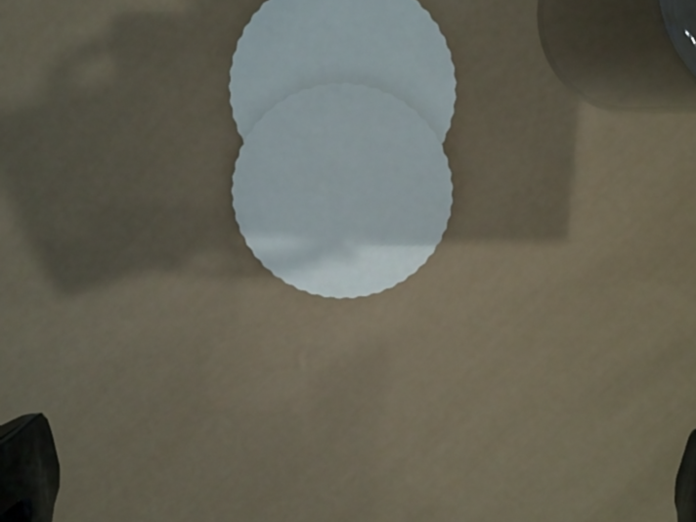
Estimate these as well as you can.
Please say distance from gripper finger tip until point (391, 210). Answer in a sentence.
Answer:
Point (391, 210) is 14 cm away.
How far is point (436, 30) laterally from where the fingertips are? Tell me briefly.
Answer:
Approximately 2 cm to the right.
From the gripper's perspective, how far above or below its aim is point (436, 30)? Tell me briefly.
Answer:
Target offset 5 cm up.
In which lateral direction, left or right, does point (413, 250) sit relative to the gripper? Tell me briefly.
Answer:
Easy: right.
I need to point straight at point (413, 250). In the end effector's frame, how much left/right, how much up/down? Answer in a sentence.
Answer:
Shift 2 cm to the right and 3 cm down.
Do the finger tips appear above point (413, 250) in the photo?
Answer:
No.
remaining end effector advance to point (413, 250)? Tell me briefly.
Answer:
Around 13 cm to go.
